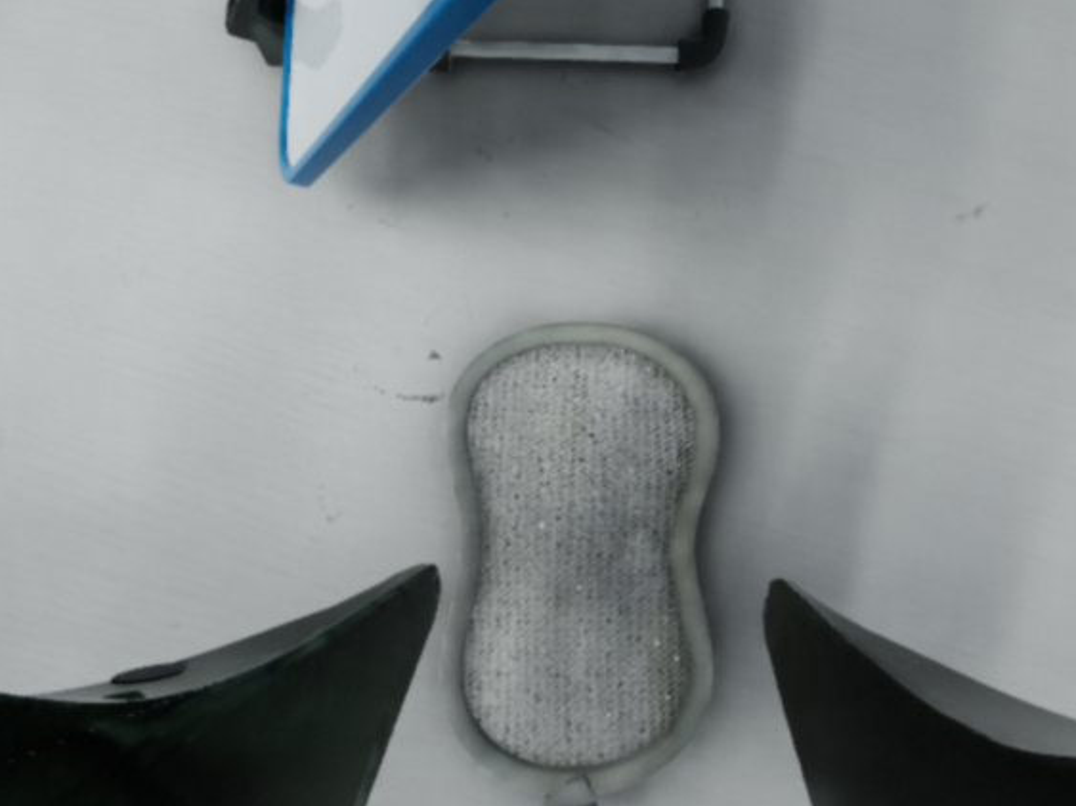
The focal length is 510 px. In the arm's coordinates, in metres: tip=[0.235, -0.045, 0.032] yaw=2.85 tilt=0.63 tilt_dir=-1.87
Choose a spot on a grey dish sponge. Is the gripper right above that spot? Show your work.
Grey dish sponge: at (601, 466)
Going straight down, the gripper lands at: (603, 522)
Offset right in the picture ~ -0.001 m
Offset up in the picture ~ 0.018 m
Picture right, in the arm's axes = (cos(yaw), sin(yaw)) = (cos(2.85), sin(2.85)) = (-0.958, 0.287)
Picture up, in the arm's axes = (-sin(yaw), cos(yaw)) = (-0.287, -0.958)
Move = offset right * picture right + offset up * picture up = -0.001 * (-0.958, 0.287) + 0.018 * (-0.287, -0.958) = (-0.004, -0.018) m
New position = tip + move = (0.235, -0.045) + (-0.004, -0.018) = (0.231, -0.063) m
Distance to move = sqrt((-0.004)**2 + (-0.018)**2) = 0.018 m
Lined up (within 0.02 m)? 0.018 < 0.02, so yes
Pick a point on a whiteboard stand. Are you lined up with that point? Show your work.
Whiteboard stand: at (706, 42)
Going straight down, the gripper lands at: (603, 522)
Offset right in the picture ~ 0.029 m
Offset up in the picture ~ 0.170 m
Picture right, in the arm's axes = (cos(yaw), sin(yaw)) = (cos(2.85), sin(2.85)) = (-0.958, 0.287)
Picture up, in the arm's axes = (-sin(yaw), cos(yaw)) = (-0.287, -0.958)
Move = offset right * picture right + offset up * picture up = 0.029 * (-0.958, 0.287) + 0.170 * (-0.287, -0.958) = (-0.077, -0.155) m
New position = tip + move = (0.235, -0.045) + (-0.077, -0.155) = (0.158, -0.200) m
Distance to move = sqrt((-0.077)**2 + (-0.155)**2) = 0.173 m
Lined up (within 0.02 m)? 0.173 >= 0.02, so no
